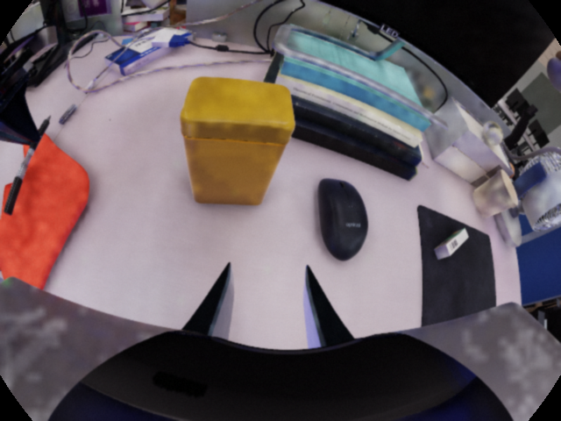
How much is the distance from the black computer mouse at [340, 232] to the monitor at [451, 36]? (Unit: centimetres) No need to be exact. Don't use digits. Thirty-four centimetres.
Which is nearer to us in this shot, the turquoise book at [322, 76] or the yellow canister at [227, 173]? The yellow canister.
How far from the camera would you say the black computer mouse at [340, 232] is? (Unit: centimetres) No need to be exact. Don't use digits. Twenty-four centimetres.
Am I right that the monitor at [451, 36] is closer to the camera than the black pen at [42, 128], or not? No.
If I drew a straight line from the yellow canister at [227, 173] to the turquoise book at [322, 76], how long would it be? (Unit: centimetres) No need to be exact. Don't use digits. Nineteen centimetres.
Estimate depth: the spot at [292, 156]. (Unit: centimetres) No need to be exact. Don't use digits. Thirty-one centimetres.
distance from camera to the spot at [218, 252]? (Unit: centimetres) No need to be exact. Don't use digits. Twenty-three centimetres.
